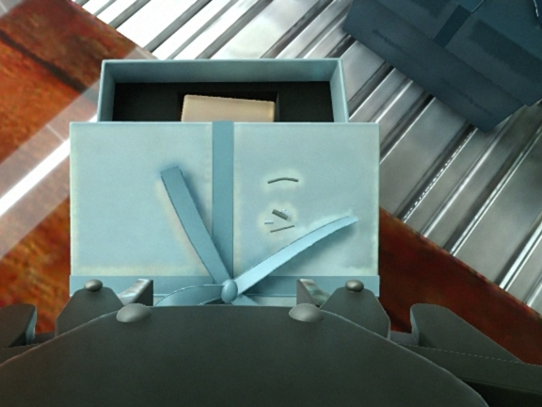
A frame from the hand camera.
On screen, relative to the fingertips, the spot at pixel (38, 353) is lower.
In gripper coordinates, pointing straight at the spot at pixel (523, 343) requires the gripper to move down.
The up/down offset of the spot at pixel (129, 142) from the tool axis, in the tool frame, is 7.0 cm up.
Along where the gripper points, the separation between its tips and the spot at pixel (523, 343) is 8.2 cm.
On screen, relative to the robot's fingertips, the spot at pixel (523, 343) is lower.
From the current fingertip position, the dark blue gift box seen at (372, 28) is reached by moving 11.6 cm to the right, 17.5 cm up and 14.4 cm forward.
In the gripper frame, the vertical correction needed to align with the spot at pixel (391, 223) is 2.2 cm up.
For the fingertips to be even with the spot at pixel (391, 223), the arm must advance 10.9 cm.
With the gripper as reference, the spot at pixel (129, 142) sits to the left.
